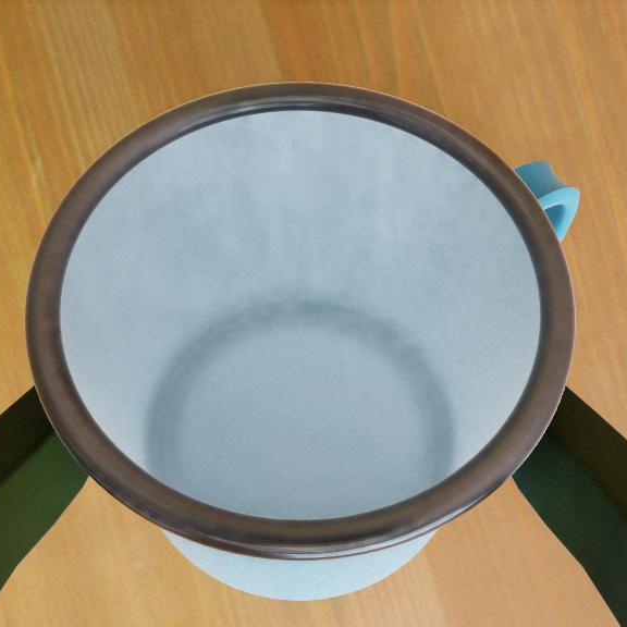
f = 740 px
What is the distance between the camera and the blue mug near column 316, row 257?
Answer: 18.7 centimetres.
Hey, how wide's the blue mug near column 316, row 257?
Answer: 8.6 centimetres.
